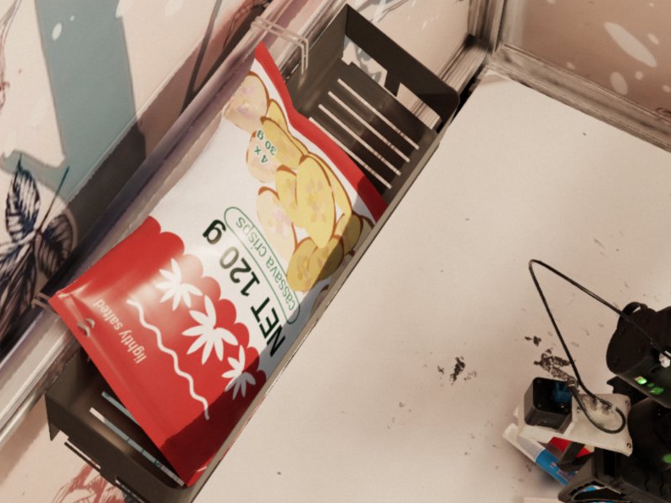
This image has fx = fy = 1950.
Measured in 3D, the distance from the clear pen cap at (531,502) to point (498,62) is 1.8 feet.
From where the picture was taken, point (501,231) is about 6.0 feet away.
Relative to the camera, point (599,212) sits at a depth of 6.1 feet.
The z-distance from the camera to the clear pen cap at (531,502) is 5.4 feet.
Point (573,75) sits 6.6 feet from the camera.
The camera's distance to point (384,198) comes out to 4.8 feet.
In this image, the depth of point (498,62) is roughly 6.6 feet.
The z-distance from the camera to point (356,350) is 5.7 feet.
